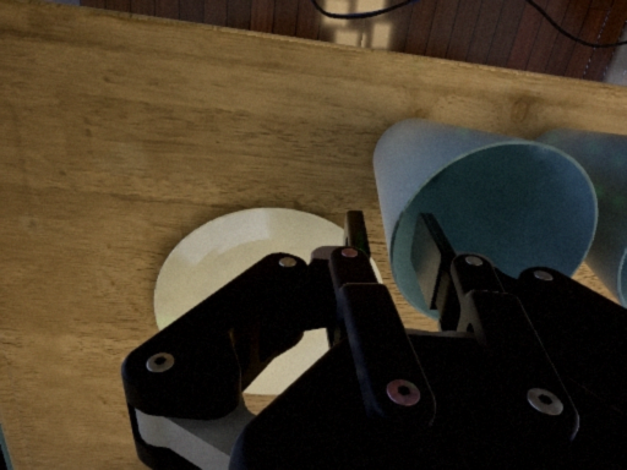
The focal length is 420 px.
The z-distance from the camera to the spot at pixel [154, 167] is 281 mm.
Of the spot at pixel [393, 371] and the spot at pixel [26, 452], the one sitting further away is the spot at pixel [26, 452].
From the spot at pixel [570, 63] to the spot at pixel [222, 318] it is 1362 mm.
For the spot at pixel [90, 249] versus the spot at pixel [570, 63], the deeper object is the spot at pixel [570, 63].
